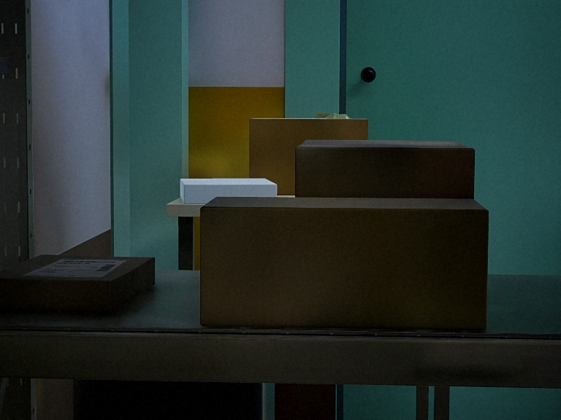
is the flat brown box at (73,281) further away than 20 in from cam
yes

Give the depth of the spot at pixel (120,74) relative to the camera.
approx. 90.3 in

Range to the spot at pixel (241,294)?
approx. 42.3 in

